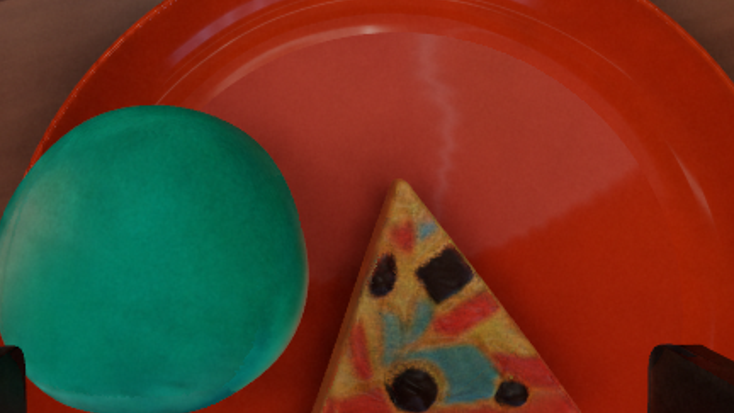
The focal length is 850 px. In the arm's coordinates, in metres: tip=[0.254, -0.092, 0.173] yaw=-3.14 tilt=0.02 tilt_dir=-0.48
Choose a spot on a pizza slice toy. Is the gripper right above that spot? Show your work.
Pizza slice toy: pixel (408, 359)
Spot straight below the gripper: (335, 301)
Offset right in the picture ≈ 0.016 m
Offset up in the picture ≈ -0.010 m
Picture right, in the arm's axes = (cos(yaw), sin(yaw)) = (cos(-3.14), sin(-3.14)) = (-1.000, -0.002)
Picture up, in the arm's axes = (-sin(yaw), cos(yaw)) = (0.002, -1.000)
Move = offset right * picture right + offset up * picture up = 0.016 * (-1.000, -0.002) + (-0.010) * (0.002, -1.000) = (-0.016, 0.010) m
Goal = tip + move = (0.254, -0.092) + (-0.016, 0.010) = (0.238, -0.082) m
Distance to move = sqrt((-0.016)^2 + 0.010^2) = 0.019 m
Lined up (within 0.02 m)? 0.019 < 0.02, so yes
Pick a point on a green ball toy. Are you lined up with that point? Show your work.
Green ball toy: pixel (157, 271)
Spot straight below the gripper: (335, 301)
Offset right in the picture ≈ -0.031 m
Offset up in the picture ≈ 0.016 m
Picture right, in the arm's axes = (cos(yaw), sin(yaw)) = (cos(-3.14), sin(-3.14)) = (-1.000, -0.002)
Picture up, in the arm's axes = (-sin(yaw), cos(yaw)) = (0.002, -1.000)
Move = offset right * picture right + offset up * picture up = -0.031 * (-1.000, -0.002) + 0.016 * (0.002, -1.000) = (0.031, -0.016) m
Goal = tip + move = (0.254, -0.092) + (0.031, -0.016) = (0.285, -0.108) m
Distance to move = sqrt(0.031^2 + (-0.016)^2) = 0.035 m
Lined up (within 0.02 m)? 0.035 >= 0.02, so no
